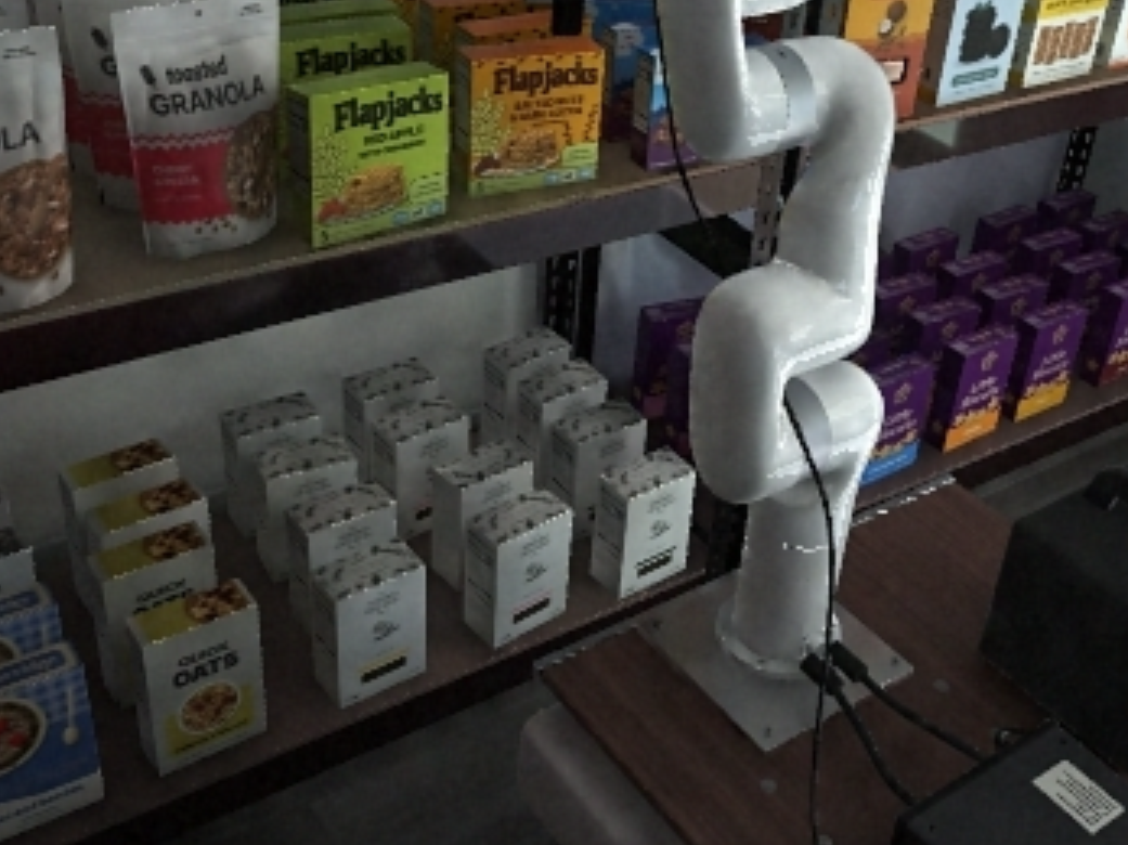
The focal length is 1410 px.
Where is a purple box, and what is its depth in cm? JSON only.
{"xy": [976, 359], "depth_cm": 224.4}
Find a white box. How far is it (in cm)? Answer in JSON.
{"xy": [518, 593], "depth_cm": 181.1}
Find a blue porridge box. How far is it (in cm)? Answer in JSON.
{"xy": [1, 765], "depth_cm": 146.0}
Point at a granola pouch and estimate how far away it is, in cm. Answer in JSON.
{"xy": [4, 186], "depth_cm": 116.2}
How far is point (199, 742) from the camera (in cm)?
161.4
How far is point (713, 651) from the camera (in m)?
1.399
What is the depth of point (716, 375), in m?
1.166
